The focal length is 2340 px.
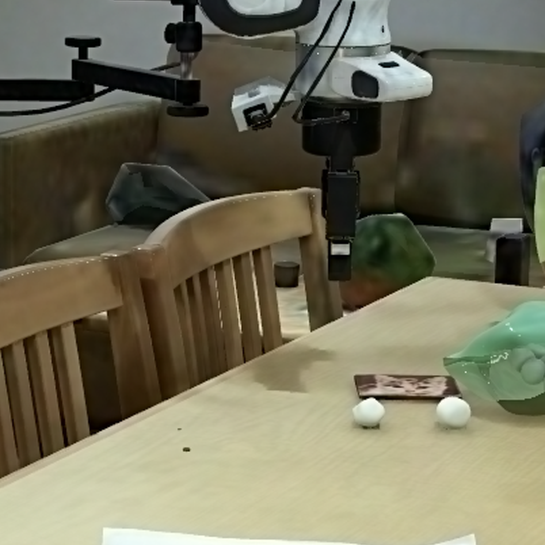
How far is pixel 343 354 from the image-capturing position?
2427 millimetres

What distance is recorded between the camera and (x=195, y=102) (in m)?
2.46

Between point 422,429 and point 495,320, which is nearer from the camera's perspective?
point 422,429

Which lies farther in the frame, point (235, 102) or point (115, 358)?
point (115, 358)

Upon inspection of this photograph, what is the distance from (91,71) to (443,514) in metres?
0.93

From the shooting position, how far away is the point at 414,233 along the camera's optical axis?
4.18 meters

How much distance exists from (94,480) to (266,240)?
0.84 m

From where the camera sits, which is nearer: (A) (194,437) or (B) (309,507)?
(B) (309,507)

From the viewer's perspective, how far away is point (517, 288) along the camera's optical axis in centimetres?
278.5

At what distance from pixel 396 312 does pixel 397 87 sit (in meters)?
0.58

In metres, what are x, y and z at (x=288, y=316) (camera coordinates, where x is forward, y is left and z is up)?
(4.134, -0.028, -0.078)

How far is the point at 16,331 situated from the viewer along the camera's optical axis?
225.1 centimetres

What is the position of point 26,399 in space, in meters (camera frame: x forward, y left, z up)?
(2.266, 0.238, -0.123)

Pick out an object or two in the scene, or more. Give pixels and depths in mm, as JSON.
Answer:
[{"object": "cat picture block", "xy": [381, 391], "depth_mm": 2247}, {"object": "marshmallow", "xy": [456, 418], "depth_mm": 2134}]

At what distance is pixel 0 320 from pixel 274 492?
0.41m

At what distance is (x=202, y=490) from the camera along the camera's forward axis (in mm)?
1934

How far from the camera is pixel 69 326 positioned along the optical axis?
7.683 ft

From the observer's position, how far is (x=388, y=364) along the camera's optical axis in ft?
7.84
